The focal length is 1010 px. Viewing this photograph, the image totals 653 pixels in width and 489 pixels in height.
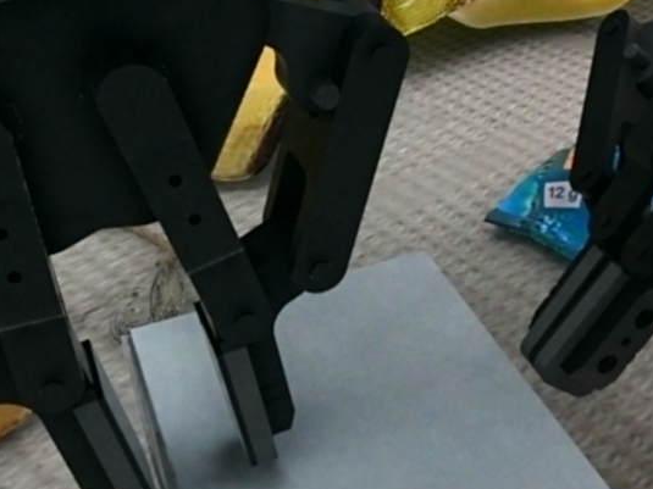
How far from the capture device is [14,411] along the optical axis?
328mm

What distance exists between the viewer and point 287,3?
0.195 m

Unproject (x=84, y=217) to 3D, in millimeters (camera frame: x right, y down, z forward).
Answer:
(-43, -5, 197)

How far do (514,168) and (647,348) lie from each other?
133 mm

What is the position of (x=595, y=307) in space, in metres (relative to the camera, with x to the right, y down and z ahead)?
(0.071, 0.017, 0.260)

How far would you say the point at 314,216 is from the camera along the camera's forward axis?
0.692 feet

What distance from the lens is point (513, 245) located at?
0.391m

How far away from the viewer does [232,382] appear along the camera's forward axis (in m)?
0.227

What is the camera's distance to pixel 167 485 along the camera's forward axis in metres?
0.302

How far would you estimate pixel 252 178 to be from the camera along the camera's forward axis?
45.5 cm

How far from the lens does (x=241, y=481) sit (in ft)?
0.806

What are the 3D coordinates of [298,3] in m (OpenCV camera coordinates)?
(-0.005, -0.045, 0.197)

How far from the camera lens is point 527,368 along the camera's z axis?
0.329m
